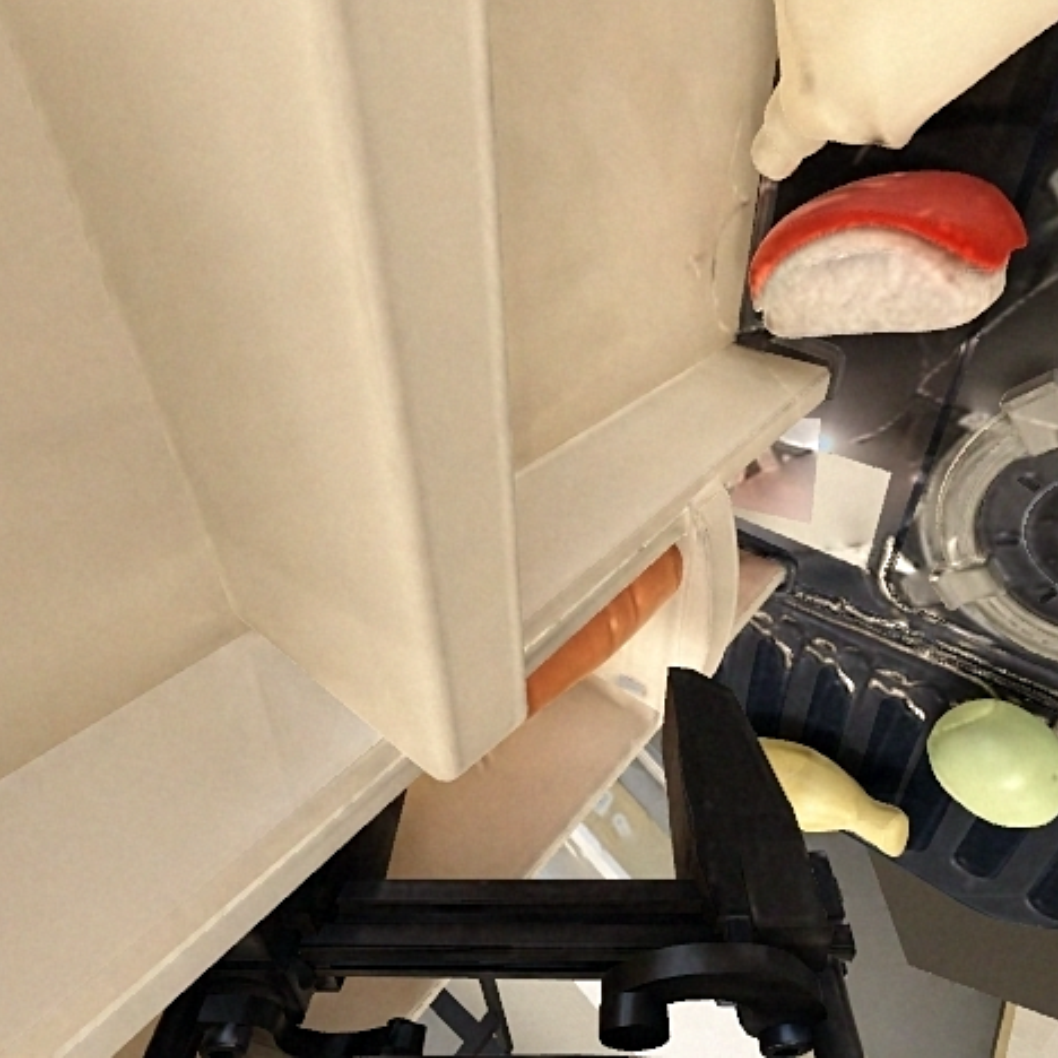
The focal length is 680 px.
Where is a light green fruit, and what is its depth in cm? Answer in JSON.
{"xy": [1013, 765], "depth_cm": 18.4}
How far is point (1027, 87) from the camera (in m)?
0.141
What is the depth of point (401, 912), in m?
0.103
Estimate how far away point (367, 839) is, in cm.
11.1
